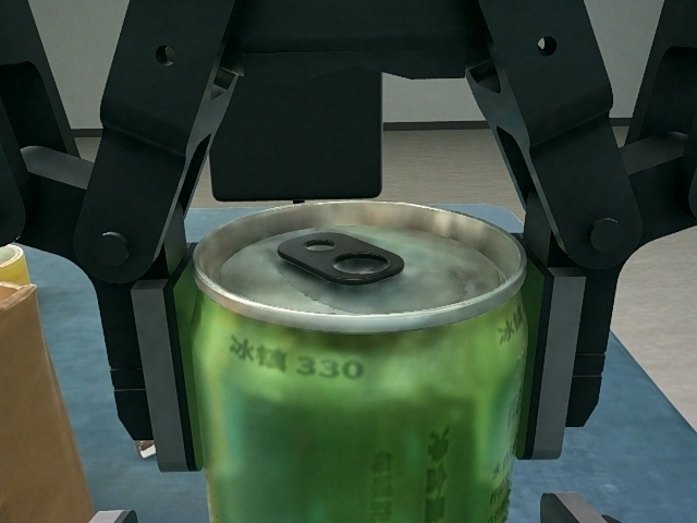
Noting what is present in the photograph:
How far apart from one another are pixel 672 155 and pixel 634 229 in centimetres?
1.4

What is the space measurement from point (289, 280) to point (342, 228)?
0.027 m

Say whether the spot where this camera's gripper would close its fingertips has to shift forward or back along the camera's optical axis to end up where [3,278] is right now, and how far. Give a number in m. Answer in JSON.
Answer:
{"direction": "forward", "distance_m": 0.424}

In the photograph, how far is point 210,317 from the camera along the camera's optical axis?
9.6 cm

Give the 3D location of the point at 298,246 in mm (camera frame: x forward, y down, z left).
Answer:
(116, -3, 9)

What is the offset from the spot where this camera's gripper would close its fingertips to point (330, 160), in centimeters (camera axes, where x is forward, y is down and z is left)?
(144.0, -31.0, 4.3)

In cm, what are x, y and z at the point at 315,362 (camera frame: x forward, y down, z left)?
(8.5, 1.3, 0.4)

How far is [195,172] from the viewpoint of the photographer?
0.112 meters

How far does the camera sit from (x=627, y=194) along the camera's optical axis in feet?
0.310

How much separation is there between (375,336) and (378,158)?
1.528m

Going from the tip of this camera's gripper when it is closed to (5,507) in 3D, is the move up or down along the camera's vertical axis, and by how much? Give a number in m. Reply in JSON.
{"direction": "down", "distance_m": 0.032}

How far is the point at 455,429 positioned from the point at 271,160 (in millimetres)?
1525

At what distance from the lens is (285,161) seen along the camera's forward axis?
1579mm

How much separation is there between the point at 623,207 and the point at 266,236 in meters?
0.065

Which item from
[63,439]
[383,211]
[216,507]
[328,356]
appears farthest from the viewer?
[63,439]

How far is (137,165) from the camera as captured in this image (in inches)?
3.59

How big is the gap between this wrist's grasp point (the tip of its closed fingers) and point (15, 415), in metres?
0.156

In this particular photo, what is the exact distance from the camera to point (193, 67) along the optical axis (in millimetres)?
82

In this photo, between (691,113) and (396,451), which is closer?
(396,451)

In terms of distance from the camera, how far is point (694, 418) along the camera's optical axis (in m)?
1.673

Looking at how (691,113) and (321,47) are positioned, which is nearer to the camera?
(321,47)

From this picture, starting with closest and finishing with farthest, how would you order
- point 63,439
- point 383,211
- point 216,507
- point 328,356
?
1. point 328,356
2. point 216,507
3. point 383,211
4. point 63,439

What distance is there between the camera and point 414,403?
86 millimetres

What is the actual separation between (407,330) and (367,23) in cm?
4.2

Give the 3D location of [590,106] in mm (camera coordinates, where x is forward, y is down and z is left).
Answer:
(85, -21, -32)

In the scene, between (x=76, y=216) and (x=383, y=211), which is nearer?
(x=76, y=216)

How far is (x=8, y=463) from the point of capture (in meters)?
0.236
